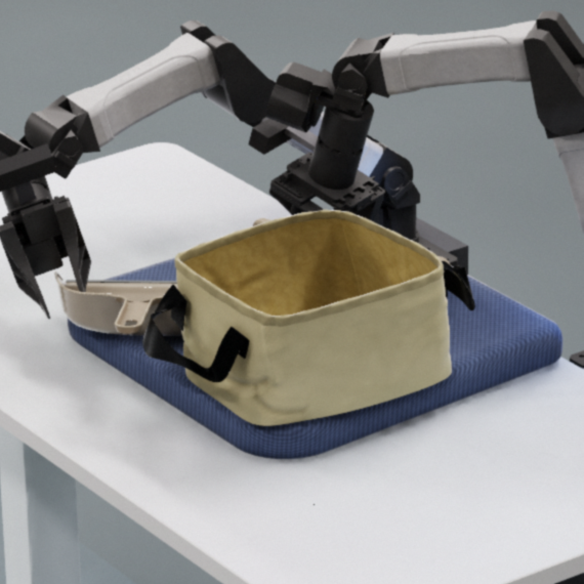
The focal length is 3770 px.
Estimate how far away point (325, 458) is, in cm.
428.3
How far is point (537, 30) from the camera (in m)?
4.357
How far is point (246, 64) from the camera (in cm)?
464.0
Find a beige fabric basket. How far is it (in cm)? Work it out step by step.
Position in the image: (319, 313)
Edge pixels: (148, 356), (467, 276)
Apparent size = √((467 − 148)² + (356 − 276)²) = 329 px
True size ≈ 38.7 cm
Distance from the camera = focal length × true size ÷ apparent size = 3770 × 38.7 ÷ 329 = 443.5 cm
